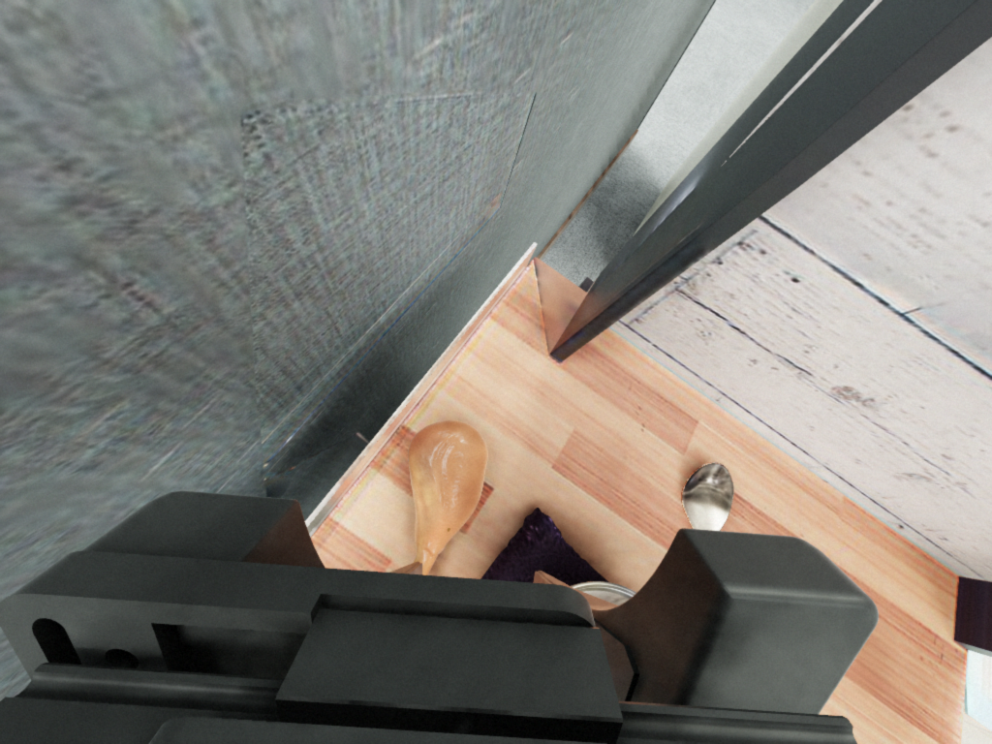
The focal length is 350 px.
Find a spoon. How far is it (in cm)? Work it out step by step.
Position in the image: (713, 489)
Opposite edges: (681, 496), (733, 496)
Apparent size = 733 - 681 = 52 px
True size ~ 3.5 cm
Depth = focal length * true size / apparent size = 350 * 3.5 / 52 = 23.6 cm
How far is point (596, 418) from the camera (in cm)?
23.7
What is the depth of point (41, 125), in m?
0.06
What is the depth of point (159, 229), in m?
0.09
